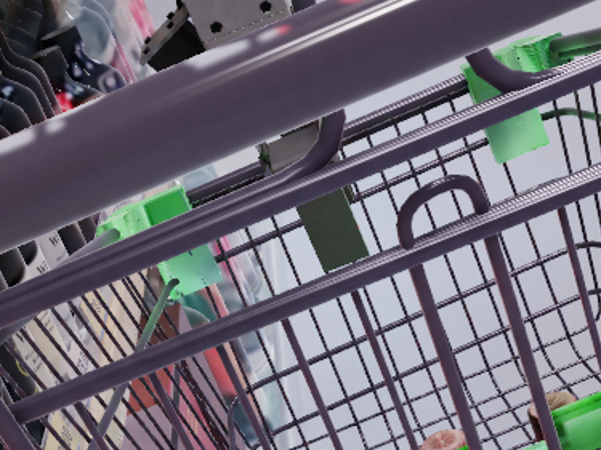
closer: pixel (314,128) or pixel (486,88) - Pixel (314,128)
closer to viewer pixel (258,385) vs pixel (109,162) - Pixel (109,162)
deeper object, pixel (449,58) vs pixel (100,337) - Pixel (100,337)
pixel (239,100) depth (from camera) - 38.5 cm
